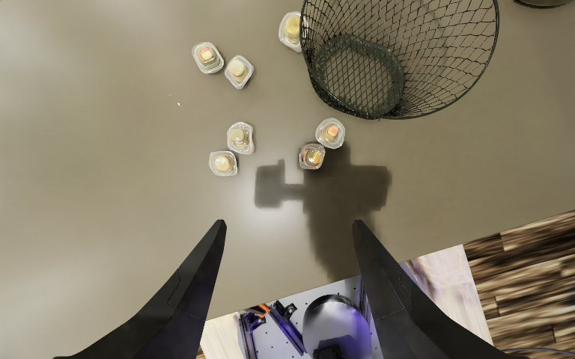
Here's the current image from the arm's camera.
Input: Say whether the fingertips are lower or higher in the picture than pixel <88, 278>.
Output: higher
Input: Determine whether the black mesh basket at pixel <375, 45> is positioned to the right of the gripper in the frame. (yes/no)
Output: yes
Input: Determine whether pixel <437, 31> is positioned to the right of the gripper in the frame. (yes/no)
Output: yes
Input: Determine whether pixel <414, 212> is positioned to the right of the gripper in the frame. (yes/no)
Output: yes
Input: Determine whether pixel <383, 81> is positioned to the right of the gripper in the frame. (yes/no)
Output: yes
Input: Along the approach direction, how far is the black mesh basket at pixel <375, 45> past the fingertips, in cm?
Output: 28.0 centimetres
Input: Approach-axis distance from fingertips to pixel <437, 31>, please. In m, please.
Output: 0.295 metres
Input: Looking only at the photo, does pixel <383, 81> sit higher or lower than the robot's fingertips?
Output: higher
